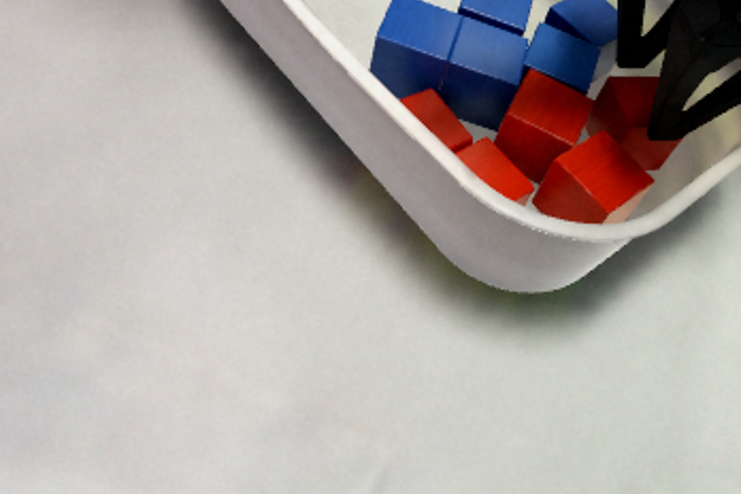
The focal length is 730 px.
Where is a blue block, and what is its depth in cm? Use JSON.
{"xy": [416, 54], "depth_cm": 30.2}
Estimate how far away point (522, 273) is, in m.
0.272
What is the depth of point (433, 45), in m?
0.304
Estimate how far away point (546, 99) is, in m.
0.305
